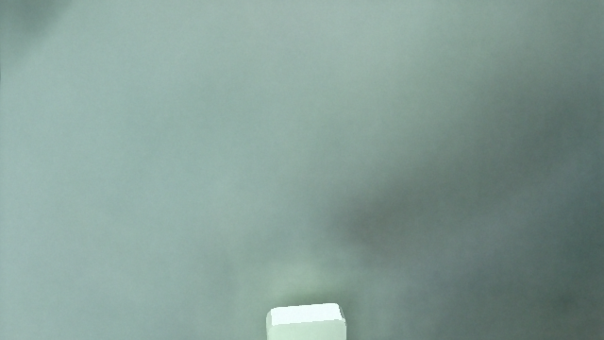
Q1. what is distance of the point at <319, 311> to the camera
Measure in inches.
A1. 6.6 inches

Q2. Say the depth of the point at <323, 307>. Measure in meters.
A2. 0.169 meters

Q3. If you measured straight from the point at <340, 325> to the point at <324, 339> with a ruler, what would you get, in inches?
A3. 0.3 inches

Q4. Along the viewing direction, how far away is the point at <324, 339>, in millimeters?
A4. 164 millimeters

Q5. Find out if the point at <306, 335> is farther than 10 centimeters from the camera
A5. yes

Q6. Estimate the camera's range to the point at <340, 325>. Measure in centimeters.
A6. 16.3 centimeters

